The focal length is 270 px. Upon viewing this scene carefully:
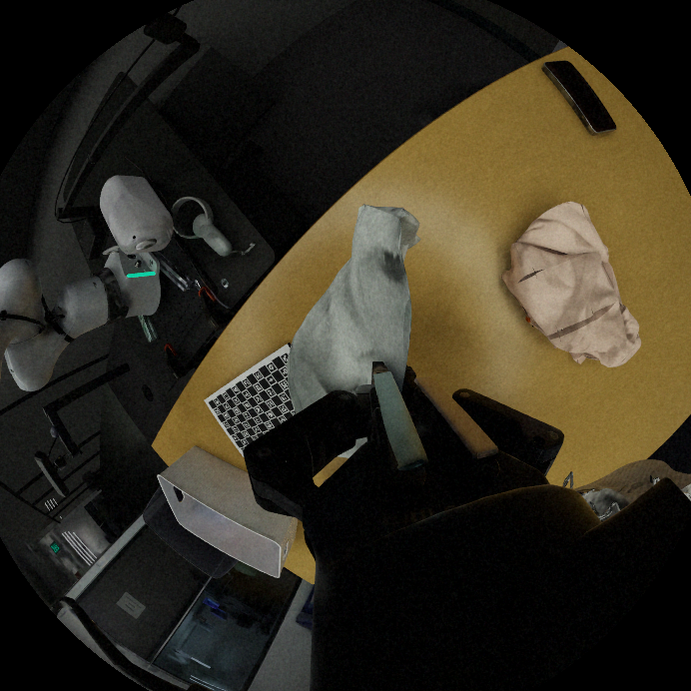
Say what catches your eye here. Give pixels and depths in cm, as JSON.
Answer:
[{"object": "headset", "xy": [144, 219], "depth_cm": 29.2}, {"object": "crumpled peach cloth", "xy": [555, 283], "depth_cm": 25.9}, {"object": "controller", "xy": [201, 227], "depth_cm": 44.3}, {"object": "white plastic basket", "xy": [213, 515], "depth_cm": 69.2}]

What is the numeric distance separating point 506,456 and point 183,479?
72.2 centimetres

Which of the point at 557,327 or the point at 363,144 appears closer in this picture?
the point at 557,327

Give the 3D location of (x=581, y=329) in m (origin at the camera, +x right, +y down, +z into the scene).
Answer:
(0.300, -0.025, 0.243)

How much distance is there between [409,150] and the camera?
31.7 cm

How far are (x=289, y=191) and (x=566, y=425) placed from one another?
160.0 centimetres

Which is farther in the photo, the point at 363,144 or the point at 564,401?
the point at 363,144

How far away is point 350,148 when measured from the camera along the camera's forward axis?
3.839 ft

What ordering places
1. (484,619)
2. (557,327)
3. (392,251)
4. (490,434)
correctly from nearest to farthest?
1. (484,619)
2. (490,434)
3. (392,251)
4. (557,327)

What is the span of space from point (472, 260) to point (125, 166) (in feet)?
3.043

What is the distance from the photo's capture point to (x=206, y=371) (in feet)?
1.800

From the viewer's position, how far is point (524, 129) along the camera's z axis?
250 millimetres

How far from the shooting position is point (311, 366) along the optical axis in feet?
0.706

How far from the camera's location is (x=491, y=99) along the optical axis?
0.246 meters

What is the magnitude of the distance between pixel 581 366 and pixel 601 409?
0.128 m

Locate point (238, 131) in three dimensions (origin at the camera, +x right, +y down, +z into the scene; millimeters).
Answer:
(-633, -1299, 1142)

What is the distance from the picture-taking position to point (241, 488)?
0.566 metres

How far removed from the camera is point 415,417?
0.127 metres
